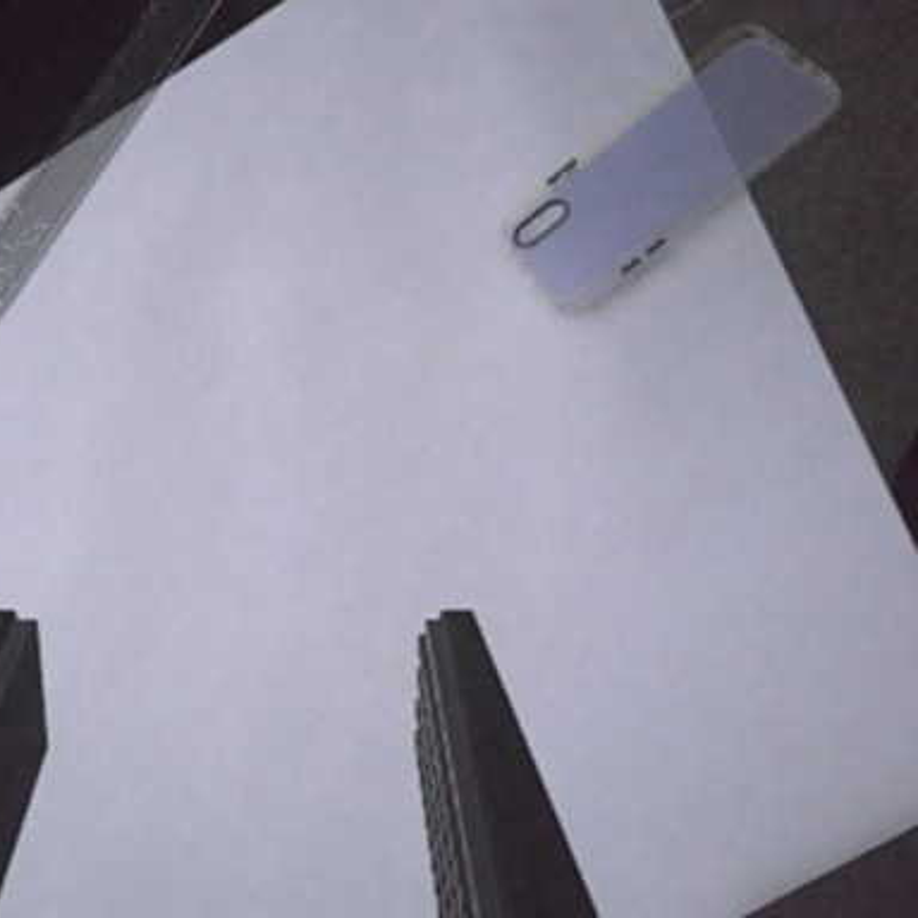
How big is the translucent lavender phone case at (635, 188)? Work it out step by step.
Actual span ≈ 15.1 cm
Edge pixels: (526, 276), (800, 56)
Span in the image = √((800 - 526)² + (276 - 56)²) = 351 px
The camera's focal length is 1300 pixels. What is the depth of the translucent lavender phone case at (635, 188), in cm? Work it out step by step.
Distance = focal length · actual span / span in the image = 1300 · 15.1 / 351 = 55.9 cm
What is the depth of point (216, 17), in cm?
194.1
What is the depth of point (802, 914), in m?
0.400
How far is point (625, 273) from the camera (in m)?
0.563
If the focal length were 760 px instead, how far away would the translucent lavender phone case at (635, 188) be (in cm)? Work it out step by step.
Distance = focal length · actual span / span in the image = 760 · 15.1 / 351 = 32.7 cm
